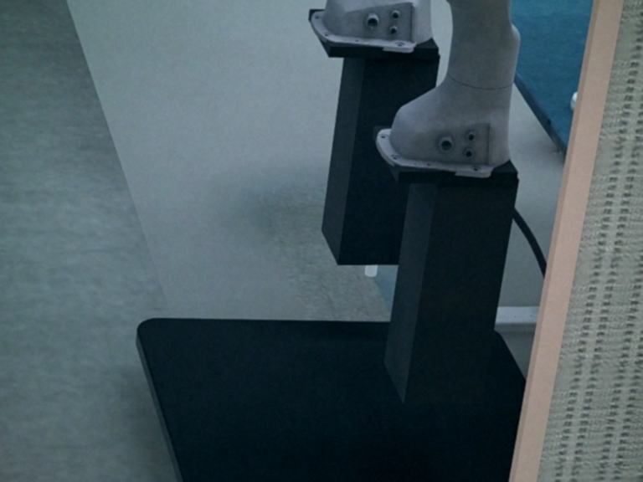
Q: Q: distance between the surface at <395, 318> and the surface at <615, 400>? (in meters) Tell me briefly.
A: Estimated: 1.08m.
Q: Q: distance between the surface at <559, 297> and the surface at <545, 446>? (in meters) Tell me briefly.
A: Estimated: 0.23m.
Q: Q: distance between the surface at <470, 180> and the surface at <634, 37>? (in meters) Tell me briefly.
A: Estimated: 1.08m.
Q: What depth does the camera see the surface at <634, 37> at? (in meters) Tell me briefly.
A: Roughly 3.17m.
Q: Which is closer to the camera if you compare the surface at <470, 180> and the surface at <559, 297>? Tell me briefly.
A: The nearer one is the surface at <559, 297>.
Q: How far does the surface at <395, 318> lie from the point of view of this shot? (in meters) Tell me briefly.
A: Around 4.48m.
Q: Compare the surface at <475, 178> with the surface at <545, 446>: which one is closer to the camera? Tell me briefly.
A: That would be the surface at <545, 446>.
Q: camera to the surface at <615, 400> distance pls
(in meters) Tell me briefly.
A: 3.43m, roughly.
